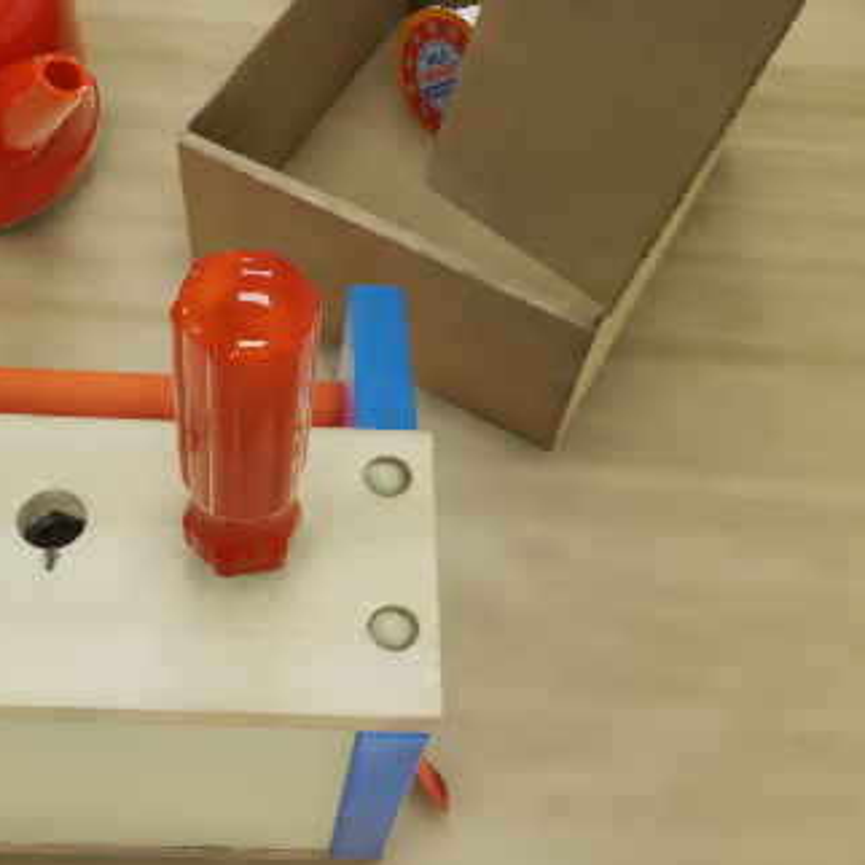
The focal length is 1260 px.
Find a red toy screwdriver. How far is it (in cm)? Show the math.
Location: (245, 498)
Endpoints: (175, 413), (310, 413)
Span in the image = 310 - 175 = 135 px
True span ≈ 2.4 cm
Distance = focal length · true span / span in the image = 1260 · 2.4 / 135 = 22.4 cm
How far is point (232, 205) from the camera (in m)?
0.407
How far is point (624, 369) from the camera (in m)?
0.450
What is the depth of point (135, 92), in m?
0.500
